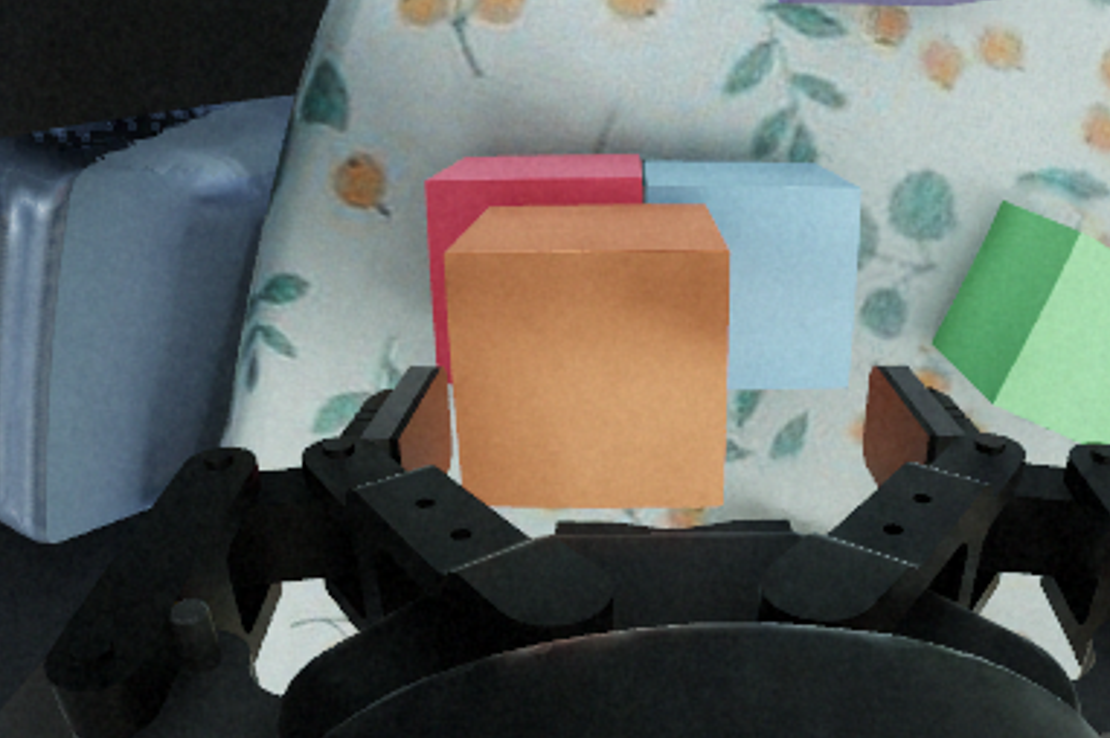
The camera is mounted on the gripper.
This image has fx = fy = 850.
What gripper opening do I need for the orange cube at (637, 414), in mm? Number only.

70

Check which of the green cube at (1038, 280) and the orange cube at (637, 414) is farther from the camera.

green cube

